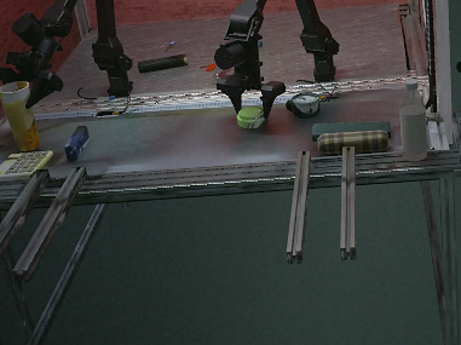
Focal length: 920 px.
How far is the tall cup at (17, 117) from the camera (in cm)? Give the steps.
Real span: about 18.0 cm
Edge pixels: (11, 82), (24, 151)
Apparent span = sqrt((24 - 11)^2 + (151 - 82)^2) = 70 px
Depth = focal length * real span / apparent span = 920 * 18.0 / 70 = 236.6 cm
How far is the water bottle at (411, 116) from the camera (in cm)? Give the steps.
Real span: about 19.8 cm
Edge pixels: (410, 78), (414, 160)
Apparent span = sqrt((414 - 410)^2 + (160 - 78)^2) = 82 px
Depth = focal length * real span / apparent span = 920 * 19.8 / 82 = 222.1 cm
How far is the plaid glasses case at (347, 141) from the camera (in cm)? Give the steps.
Real span: about 17.4 cm
Edge pixels: (317, 144), (388, 139)
Apparent span = sqrt((388 - 317)^2 + (144 - 139)^2) = 71 px
Depth = focal length * real span / apparent span = 920 * 17.4 / 71 = 225.5 cm
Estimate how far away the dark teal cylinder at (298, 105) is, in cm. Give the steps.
Real span: about 9.8 cm
Edge pixels: (285, 105), (320, 105)
Apparent span = 320 - 285 = 35 px
Depth = focal length * real span / apparent span = 920 * 9.8 / 35 = 257.6 cm
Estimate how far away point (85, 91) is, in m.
2.781
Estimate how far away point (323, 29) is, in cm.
261.9
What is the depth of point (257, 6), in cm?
233.4
